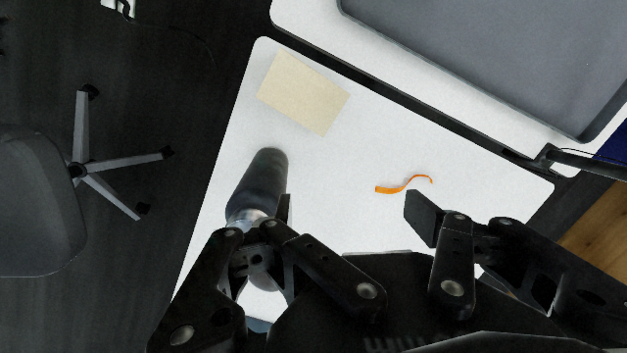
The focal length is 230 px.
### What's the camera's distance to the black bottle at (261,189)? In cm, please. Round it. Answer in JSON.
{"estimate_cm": 28}

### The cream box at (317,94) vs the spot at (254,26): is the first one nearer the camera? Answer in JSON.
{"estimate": true}

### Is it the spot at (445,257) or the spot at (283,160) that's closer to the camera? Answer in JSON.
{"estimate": "spot at (445,257)"}

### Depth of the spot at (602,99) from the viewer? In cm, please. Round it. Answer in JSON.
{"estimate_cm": 48}

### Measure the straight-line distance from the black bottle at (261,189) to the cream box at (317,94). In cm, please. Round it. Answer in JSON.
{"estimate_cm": 20}

